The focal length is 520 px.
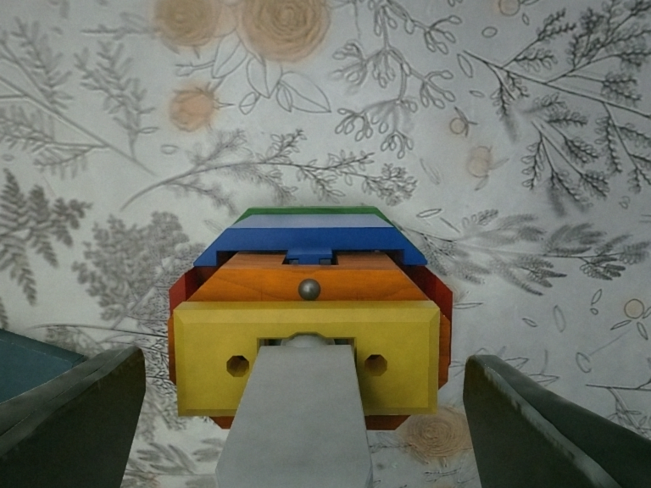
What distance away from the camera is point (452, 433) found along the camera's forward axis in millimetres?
247

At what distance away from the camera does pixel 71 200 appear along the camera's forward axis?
232 millimetres

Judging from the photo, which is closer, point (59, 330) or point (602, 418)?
point (602, 418)

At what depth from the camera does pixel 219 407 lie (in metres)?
0.128

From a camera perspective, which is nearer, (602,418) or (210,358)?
(602,418)

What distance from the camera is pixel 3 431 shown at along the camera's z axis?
0.266 ft

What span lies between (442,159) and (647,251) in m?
0.104

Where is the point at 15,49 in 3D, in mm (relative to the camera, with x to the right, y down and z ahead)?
(-134, -84, 223)

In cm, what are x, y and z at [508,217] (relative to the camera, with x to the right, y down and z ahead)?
(8.3, -1.2, 23.4)

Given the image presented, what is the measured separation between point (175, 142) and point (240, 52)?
48mm

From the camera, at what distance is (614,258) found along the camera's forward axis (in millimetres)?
237

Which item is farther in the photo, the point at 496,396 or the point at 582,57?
the point at 582,57

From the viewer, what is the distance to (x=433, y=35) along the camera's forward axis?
0.734ft

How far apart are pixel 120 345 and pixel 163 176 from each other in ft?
0.266

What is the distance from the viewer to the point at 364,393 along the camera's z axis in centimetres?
12.8

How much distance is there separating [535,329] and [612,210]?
0.064 m

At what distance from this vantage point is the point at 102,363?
112mm

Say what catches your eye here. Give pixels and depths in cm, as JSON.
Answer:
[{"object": "blue panel", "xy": [347, 231], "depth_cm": 15.9}, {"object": "yellow block", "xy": [395, 323], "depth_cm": 12.6}]
